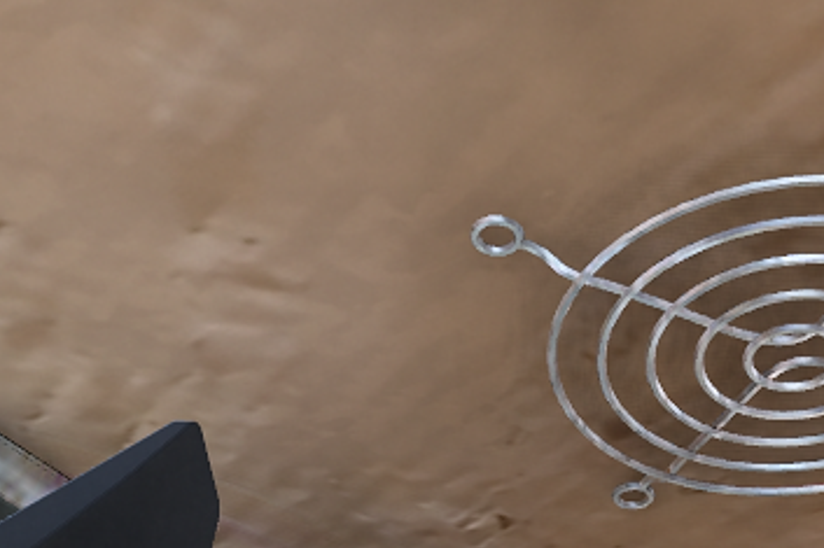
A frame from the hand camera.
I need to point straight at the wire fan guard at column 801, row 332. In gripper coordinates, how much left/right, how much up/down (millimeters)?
right: 31 millimeters; down: 11 millimeters
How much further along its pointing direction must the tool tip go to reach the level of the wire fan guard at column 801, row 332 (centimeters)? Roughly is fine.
roughly 4 centimeters
